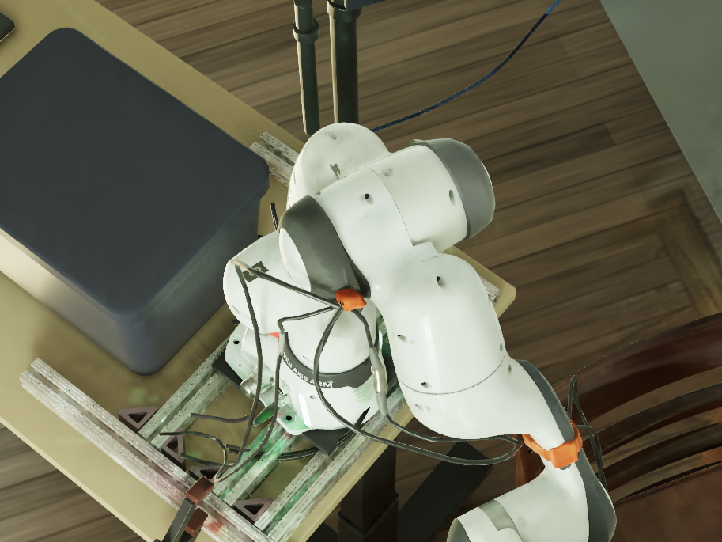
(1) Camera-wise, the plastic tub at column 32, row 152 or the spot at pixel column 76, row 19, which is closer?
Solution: The plastic tub at column 32, row 152, it seems.
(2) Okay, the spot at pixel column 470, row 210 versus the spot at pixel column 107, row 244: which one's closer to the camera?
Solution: It looks like the spot at pixel column 470, row 210 is nearer.
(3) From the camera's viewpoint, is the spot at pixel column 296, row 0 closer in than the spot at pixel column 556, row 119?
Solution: Yes
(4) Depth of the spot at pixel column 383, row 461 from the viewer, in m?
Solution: Estimated at 2.43 m.
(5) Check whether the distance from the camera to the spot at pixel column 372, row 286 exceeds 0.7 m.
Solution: Yes
